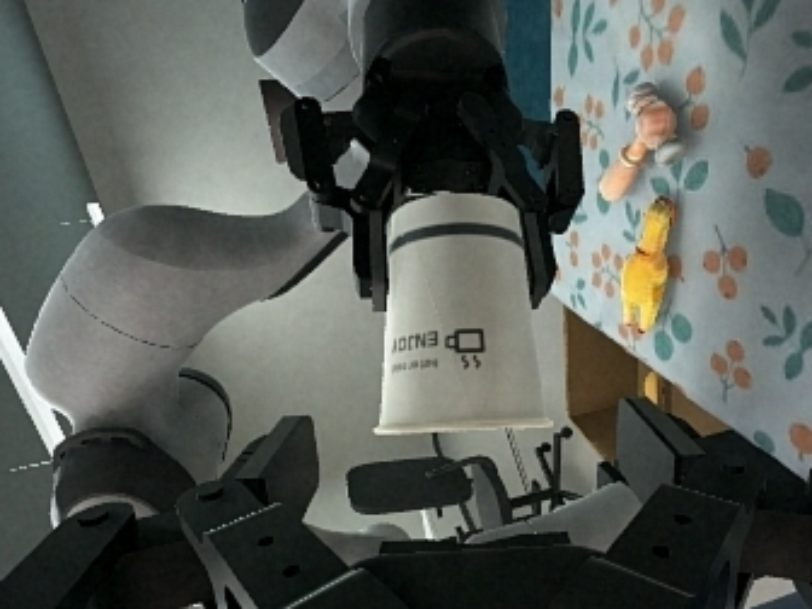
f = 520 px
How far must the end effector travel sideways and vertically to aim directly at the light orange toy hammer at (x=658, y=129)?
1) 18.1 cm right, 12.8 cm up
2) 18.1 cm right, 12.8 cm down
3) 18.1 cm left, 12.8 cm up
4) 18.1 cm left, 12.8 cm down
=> 1)
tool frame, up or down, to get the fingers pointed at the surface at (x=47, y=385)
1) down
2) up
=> 1)
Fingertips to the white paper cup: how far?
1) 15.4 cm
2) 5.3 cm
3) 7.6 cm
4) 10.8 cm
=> 2)
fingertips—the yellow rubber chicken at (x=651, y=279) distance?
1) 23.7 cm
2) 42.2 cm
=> 2)
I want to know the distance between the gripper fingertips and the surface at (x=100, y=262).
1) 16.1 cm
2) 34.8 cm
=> 2)
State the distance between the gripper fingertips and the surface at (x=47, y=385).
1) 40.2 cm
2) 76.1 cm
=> 1)
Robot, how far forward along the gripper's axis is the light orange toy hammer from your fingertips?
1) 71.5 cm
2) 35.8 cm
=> 2)
